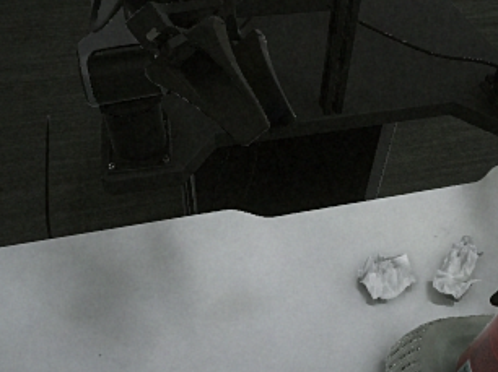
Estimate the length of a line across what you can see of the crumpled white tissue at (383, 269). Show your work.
Actual span ≈ 5.4 cm
Edges: (377, 254), (395, 297)
Span in pixels = √((395 − 377)² + (297 − 254)²) = 47 px
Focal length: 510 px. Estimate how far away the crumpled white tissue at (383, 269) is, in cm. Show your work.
Distance = focal length × actual span ÷ span in pixels = 510 × 5.4 ÷ 47 = 58.6 cm
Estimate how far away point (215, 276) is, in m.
0.611
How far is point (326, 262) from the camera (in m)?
0.637
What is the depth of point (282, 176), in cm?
106.1
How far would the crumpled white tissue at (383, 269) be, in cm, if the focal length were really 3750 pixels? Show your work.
Distance = focal length × actual span ÷ span in pixels = 3750 × 5.4 ÷ 47 = 430.9 cm
